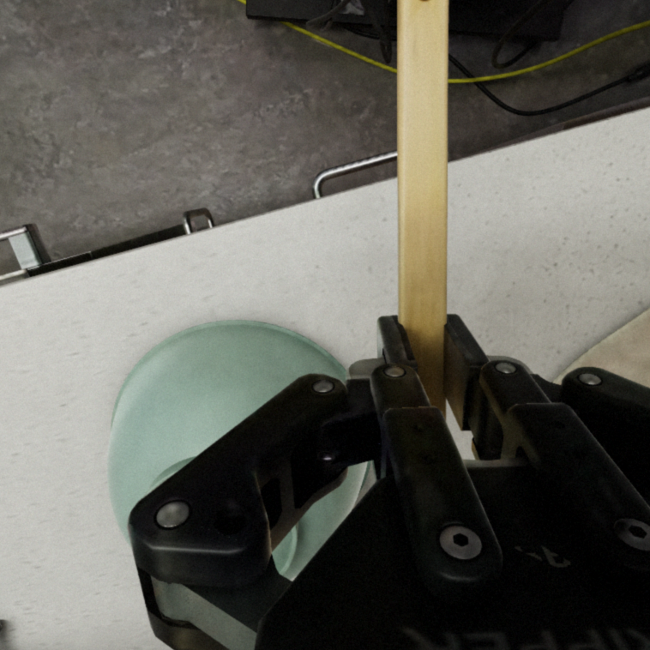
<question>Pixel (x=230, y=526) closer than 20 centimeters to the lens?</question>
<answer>Yes.</answer>
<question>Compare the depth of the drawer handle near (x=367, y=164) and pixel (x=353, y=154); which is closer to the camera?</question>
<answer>The drawer handle near (x=367, y=164).</answer>
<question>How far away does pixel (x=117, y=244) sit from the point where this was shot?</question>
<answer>62.4 centimeters.</answer>
